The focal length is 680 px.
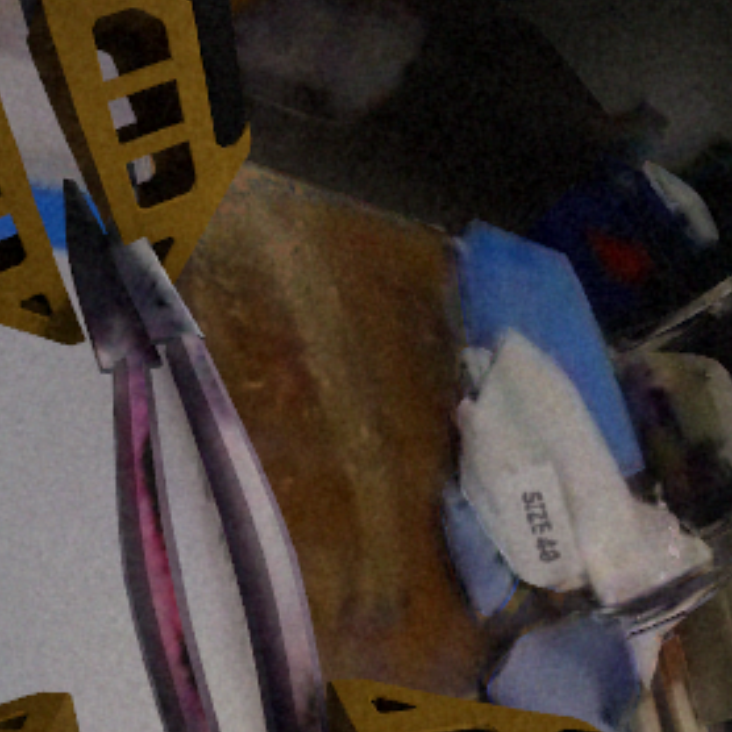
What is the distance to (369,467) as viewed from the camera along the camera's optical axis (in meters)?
0.47

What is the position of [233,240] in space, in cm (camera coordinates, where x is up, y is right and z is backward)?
(9.5, -9.9, -50.1)

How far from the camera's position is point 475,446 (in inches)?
21.19

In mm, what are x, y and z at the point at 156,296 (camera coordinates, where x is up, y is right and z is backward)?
(11, -32, -100)

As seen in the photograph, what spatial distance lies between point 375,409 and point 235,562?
41.4 centimetres

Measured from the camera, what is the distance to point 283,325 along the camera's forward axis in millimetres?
484

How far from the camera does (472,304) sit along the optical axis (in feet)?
2.18

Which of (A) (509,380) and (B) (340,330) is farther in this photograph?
(A) (509,380)

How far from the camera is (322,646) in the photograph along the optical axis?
14.50 inches

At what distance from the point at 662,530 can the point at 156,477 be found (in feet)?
1.79

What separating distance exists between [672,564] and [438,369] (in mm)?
258

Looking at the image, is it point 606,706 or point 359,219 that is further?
point 359,219

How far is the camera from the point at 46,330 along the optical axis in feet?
0.35

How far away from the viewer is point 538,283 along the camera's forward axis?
2.423 ft

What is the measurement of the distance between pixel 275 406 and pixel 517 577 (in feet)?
0.76

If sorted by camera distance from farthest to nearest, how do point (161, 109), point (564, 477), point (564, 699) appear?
point (564, 477), point (564, 699), point (161, 109)

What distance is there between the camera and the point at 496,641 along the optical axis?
46.0 centimetres
